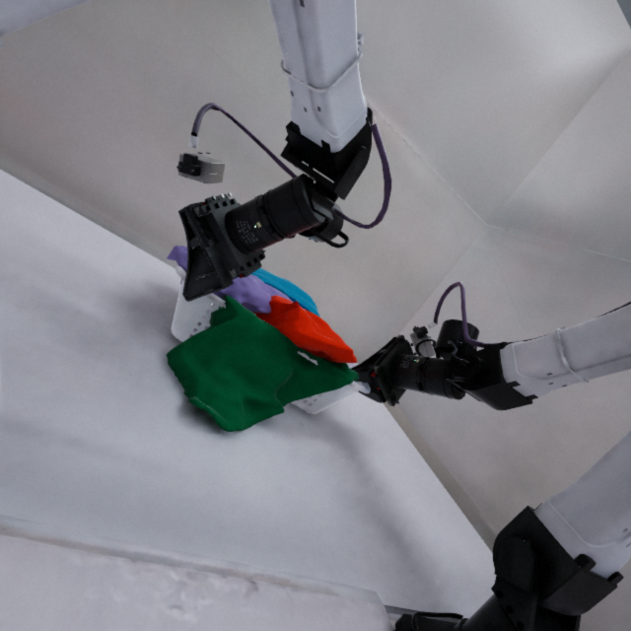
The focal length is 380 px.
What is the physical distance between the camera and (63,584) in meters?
0.21

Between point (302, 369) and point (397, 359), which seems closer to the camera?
point (302, 369)

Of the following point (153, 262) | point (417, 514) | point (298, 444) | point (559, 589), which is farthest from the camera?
point (153, 262)

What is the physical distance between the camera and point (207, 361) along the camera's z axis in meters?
0.49

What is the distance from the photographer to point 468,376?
1.584 ft

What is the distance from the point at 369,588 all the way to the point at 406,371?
300 mm

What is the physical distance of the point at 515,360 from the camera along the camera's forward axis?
460 mm

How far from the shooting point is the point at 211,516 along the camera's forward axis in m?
0.33

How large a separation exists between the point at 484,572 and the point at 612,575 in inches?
10.42

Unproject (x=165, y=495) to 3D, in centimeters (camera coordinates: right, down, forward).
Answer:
(-12.5, 15.0, 31.4)

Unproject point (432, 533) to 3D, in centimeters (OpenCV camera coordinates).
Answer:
(17.1, 32.0, 55.3)

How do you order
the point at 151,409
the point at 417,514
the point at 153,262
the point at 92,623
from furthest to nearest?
the point at 153,262
the point at 417,514
the point at 151,409
the point at 92,623

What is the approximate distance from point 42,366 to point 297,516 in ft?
0.95

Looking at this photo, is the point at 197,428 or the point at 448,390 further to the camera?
the point at 448,390

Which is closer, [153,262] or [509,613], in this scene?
[509,613]

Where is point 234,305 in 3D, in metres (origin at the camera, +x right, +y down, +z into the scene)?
(-0.111, -0.014, 0.512)

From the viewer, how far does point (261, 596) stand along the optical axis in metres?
0.29

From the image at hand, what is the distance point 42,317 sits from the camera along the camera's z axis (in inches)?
16.21

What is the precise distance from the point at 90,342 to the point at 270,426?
0.25 metres

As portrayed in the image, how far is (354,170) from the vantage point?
0.40 meters

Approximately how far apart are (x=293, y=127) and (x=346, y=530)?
1.449ft

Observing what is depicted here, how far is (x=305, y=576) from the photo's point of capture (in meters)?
0.34

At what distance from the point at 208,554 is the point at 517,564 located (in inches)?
10.59
